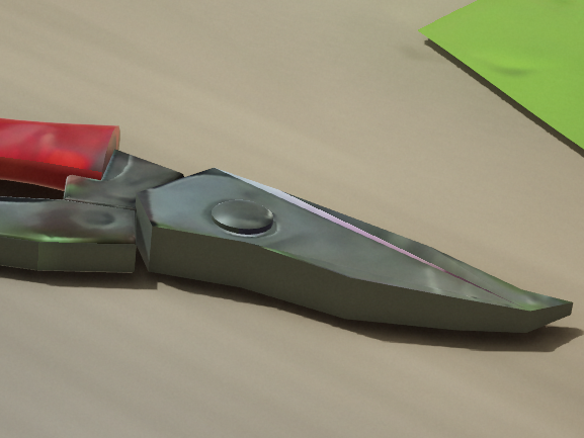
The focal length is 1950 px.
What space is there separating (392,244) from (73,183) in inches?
2.52

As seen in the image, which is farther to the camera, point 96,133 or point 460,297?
point 96,133

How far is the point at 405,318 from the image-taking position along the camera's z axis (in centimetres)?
35.9

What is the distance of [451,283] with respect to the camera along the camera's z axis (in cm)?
36.4

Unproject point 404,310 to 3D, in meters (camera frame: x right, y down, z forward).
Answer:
(0.021, 0.017, 0.358)

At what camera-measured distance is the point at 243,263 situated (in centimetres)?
36.4

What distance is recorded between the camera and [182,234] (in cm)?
36.3

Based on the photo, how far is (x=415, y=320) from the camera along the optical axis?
1.179ft

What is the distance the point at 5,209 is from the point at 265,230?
0.049m

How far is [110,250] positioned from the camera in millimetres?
363

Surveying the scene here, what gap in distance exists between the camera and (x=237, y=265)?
36.4 cm

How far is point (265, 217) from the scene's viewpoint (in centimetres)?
37.0

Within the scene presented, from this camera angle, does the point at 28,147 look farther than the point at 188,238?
Yes

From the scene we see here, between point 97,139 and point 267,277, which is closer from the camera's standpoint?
point 267,277

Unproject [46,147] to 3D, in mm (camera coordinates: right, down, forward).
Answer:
(-49, -14, 388)
